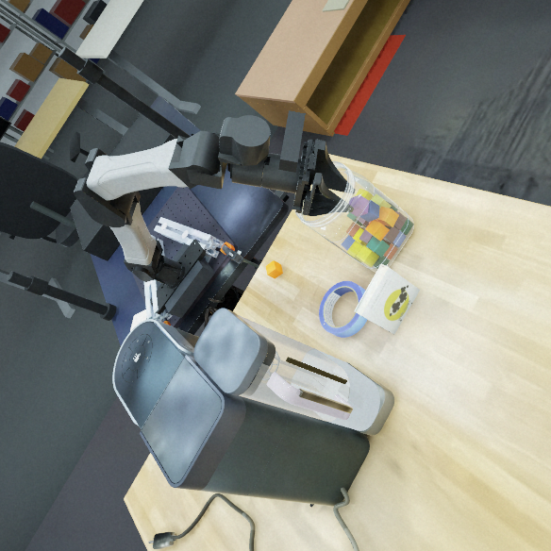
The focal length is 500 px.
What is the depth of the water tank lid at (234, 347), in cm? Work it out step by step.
Physical size ≈ 8.2 cm
Edges: (211, 377), (251, 327)
Size in the image = sqrt((251 - 211)^2 + (377 - 327)^2) = 64 px
Distance = focal length * physical size / size in the image = 500 * 8.2 / 64 = 64.1 cm
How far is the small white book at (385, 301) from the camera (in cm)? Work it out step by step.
Physical size ≈ 8.9 cm
Edges: (373, 323), (400, 276)
Size in the image = sqrt((400 - 373)^2 + (323 - 276)^2) = 54 px
Distance = focal length * physical size / size in the image = 500 * 8.9 / 54 = 82.4 cm
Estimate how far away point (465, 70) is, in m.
2.08
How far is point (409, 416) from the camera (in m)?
0.76
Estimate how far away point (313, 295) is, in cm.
100.8
